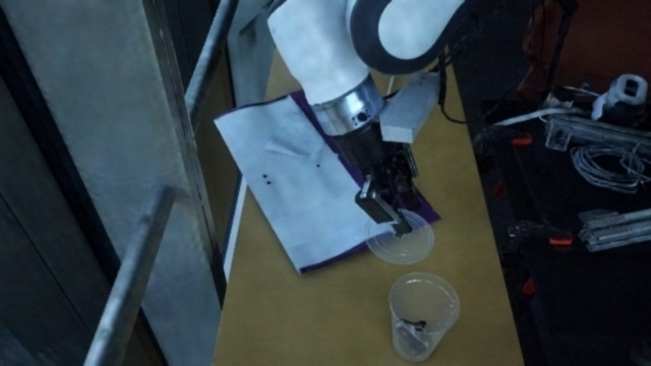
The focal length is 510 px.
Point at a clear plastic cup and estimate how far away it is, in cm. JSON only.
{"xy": [412, 305], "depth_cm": 76.7}
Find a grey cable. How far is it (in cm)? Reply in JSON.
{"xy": [633, 157], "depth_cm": 101.8}
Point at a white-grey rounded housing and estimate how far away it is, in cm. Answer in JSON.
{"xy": [623, 101], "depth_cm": 108.1}
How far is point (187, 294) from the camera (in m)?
0.97
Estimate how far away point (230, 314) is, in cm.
80.5
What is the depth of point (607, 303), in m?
0.82
